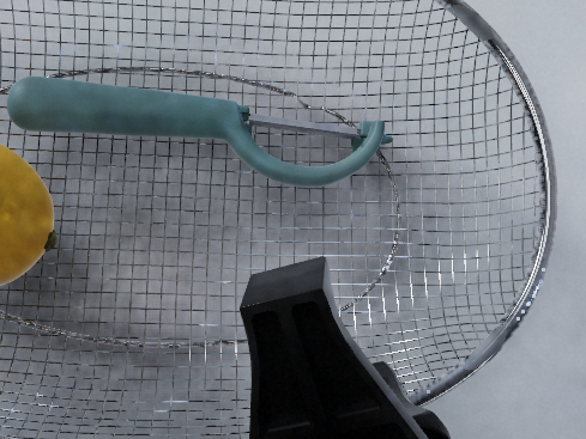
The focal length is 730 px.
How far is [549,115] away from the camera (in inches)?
14.45

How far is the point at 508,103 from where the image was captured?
0.37 m

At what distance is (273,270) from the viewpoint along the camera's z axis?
0.593ft

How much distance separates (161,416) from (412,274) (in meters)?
0.13

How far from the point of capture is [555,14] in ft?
1.26

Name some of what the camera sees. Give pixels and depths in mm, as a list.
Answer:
- silver wire mesh basket [547, 214]: 280 mm
- teal peeler [65, 99]: 303 mm

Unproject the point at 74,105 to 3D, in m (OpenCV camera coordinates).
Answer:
(-0.091, -0.047, 0.304)

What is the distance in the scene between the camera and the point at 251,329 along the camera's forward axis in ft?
0.55

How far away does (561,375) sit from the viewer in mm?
330

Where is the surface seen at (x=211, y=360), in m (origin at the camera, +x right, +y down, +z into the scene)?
(-0.035, 0.061, 0.318)

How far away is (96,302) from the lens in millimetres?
321

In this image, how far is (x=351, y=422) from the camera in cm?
17.3

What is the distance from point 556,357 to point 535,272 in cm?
7.8

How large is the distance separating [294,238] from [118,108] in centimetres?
9.4

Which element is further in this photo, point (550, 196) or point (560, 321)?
point (560, 321)

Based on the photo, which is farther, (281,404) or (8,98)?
(8,98)

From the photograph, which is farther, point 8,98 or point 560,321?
point 560,321

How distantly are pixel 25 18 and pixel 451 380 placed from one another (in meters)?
0.26
